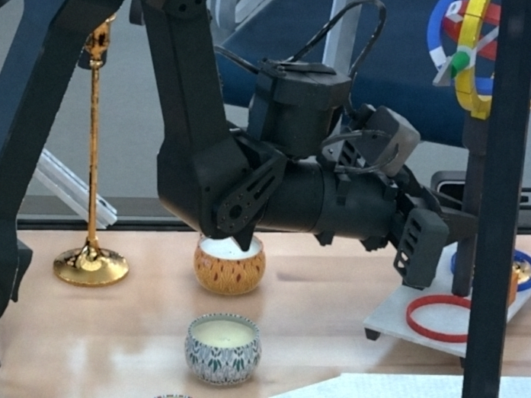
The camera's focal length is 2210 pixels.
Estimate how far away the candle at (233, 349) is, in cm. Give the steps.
Real size: about 6.2 cm
Endpoints: (183, 349), (262, 349)
Apparent size = 262 - 183 = 79 px
Depth = focal length * real size / apparent size = 2210 * 6.2 / 79 = 173.4 cm
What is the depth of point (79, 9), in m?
1.533
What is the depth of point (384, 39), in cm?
327.0
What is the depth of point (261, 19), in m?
3.344
